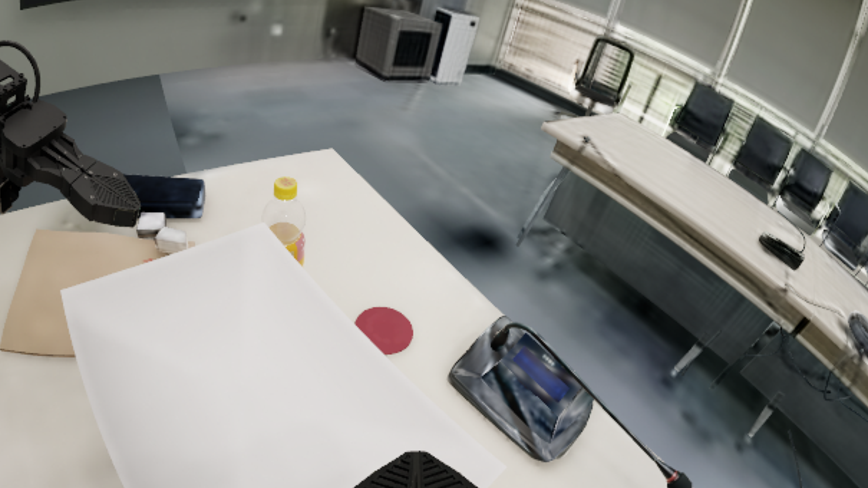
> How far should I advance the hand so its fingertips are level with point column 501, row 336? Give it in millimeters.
Around 411 mm.
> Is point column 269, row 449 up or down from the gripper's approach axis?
Down.
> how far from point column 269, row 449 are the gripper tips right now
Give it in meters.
Around 0.133 m.
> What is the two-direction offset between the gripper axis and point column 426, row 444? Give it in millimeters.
Right: 7 mm / down: 46 mm.
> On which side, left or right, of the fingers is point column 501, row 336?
Right.
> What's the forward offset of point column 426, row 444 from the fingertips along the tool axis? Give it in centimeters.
Around 11.2 cm.
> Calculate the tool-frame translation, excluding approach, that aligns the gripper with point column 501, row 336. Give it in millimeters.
Right: 118 mm / down: 42 mm.
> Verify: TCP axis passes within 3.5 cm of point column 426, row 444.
No.
